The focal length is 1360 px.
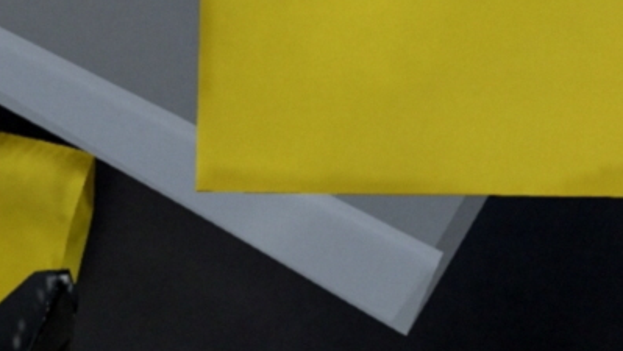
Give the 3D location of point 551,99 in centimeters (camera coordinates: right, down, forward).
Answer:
(2.1, -0.7, 11.6)

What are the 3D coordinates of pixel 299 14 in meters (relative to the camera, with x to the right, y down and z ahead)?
(-0.001, -0.014, 0.119)

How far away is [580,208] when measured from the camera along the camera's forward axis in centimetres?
30.9

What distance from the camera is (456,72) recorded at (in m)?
0.12

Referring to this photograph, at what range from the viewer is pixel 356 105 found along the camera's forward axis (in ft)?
0.38

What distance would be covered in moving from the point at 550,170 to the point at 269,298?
198 millimetres

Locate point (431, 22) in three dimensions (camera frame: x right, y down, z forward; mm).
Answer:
(10, -13, 118)

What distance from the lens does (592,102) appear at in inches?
4.56

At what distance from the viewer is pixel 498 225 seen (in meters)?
0.31

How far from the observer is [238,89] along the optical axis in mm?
118

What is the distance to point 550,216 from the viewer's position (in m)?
0.31

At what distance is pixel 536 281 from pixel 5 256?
118 millimetres

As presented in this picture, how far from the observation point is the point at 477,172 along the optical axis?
0.12 meters

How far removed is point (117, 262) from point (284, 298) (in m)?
0.04

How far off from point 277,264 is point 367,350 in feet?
0.09

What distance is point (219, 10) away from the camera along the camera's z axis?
119 millimetres
